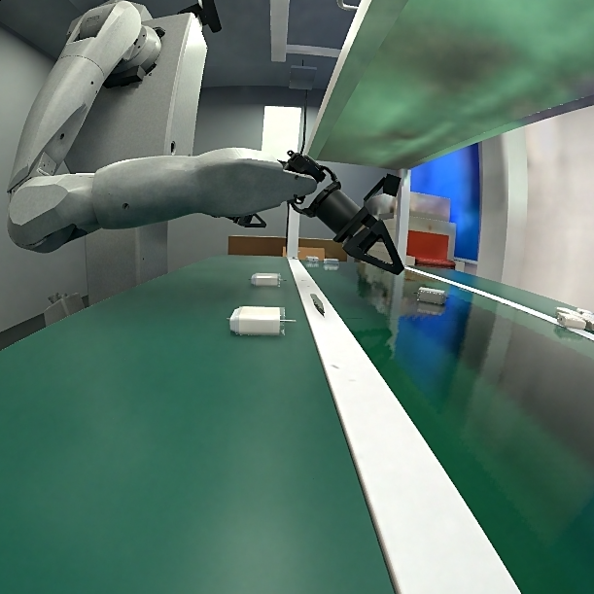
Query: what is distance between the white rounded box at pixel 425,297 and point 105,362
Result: Straight line: 480 mm.
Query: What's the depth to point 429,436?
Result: That's 136 mm.
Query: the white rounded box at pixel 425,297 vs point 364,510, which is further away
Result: Farther: the white rounded box at pixel 425,297
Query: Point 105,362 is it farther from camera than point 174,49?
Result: no
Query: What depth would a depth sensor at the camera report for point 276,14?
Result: Depth: 646 mm.
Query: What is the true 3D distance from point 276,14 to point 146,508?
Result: Just about 1177 mm.
